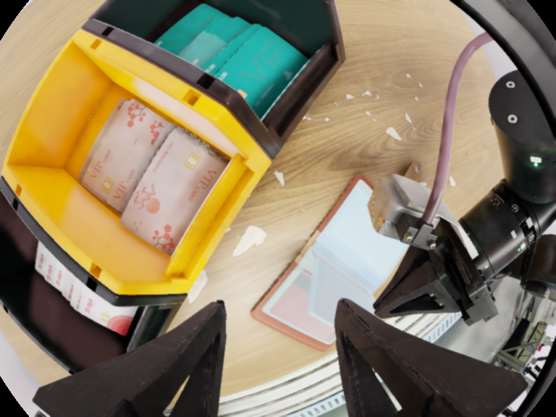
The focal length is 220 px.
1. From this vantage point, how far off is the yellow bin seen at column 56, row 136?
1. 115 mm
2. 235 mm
1
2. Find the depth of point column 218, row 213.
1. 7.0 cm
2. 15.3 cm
2
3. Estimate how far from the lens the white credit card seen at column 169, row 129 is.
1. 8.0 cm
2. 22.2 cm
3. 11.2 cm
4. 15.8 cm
4
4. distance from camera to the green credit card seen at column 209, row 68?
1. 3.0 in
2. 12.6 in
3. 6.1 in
3
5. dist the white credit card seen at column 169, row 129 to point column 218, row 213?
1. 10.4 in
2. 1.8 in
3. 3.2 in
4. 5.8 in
3
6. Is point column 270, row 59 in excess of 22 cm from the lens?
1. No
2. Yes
1
